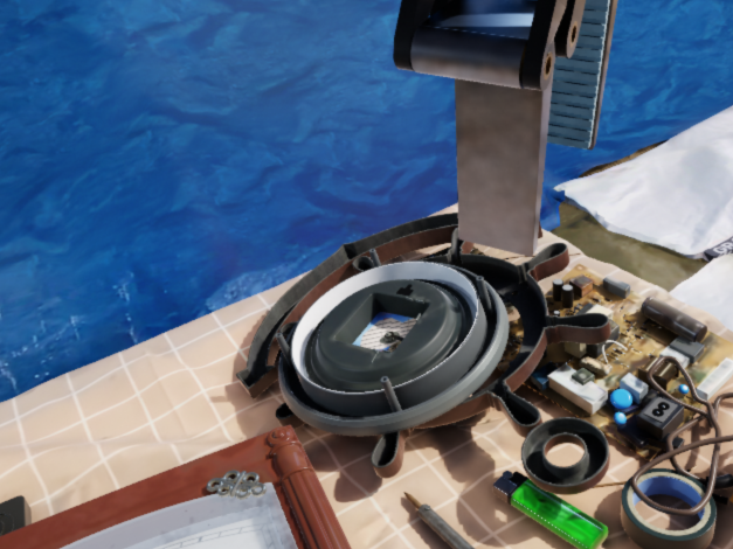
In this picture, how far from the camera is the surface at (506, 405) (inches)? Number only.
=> 21.6
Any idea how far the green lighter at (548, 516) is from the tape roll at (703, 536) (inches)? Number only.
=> 3.7
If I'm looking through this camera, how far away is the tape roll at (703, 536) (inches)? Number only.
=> 17.6
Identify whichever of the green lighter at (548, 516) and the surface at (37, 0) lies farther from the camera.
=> surface at (37, 0)
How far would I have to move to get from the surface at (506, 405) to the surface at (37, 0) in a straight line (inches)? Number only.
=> 55.4
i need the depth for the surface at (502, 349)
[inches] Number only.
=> 22.4
